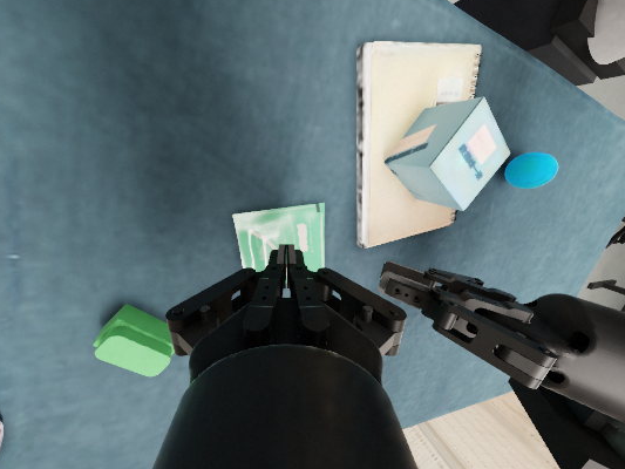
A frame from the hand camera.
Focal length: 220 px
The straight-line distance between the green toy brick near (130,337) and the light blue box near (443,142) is 12.7 inches.
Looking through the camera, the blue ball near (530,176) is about 13.1 inches away.
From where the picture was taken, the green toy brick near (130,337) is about 6.9 inches away.
